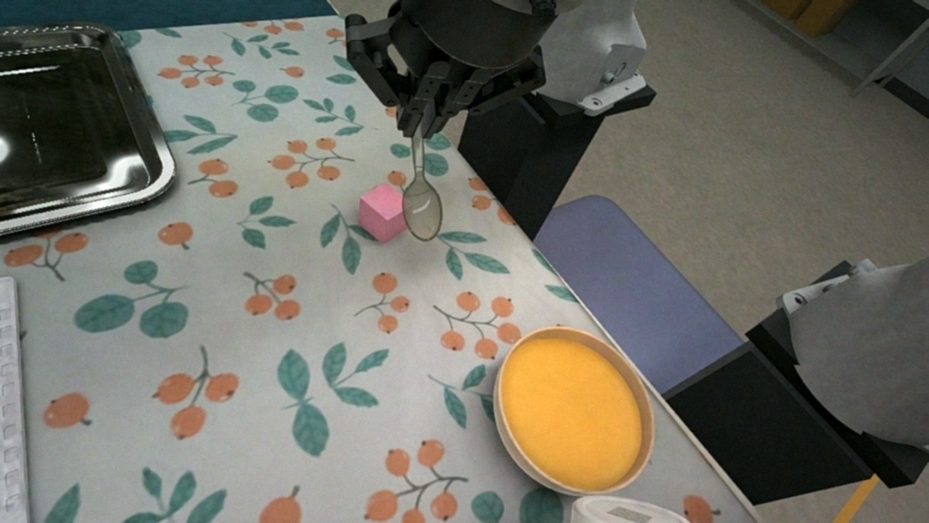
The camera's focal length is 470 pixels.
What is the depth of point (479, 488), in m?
0.33
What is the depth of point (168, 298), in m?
0.36
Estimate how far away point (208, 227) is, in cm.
40.2
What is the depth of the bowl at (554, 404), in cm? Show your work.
True size ≈ 12.1 cm
Opposite edges: (574, 328), (574, 495)
Apparent size = 495 - 328 = 167 px
Depth = focal length · true size / apparent size = 470 · 12.1 / 167 = 34.1 cm
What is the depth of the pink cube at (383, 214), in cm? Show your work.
True size ≈ 4.9 cm
Opposite edges: (368, 191), (397, 235)
Apparent size = √((397 - 368)² + (235 - 191)²) = 53 px
Depth = focal length · true size / apparent size = 470 · 4.9 / 53 = 43.5 cm
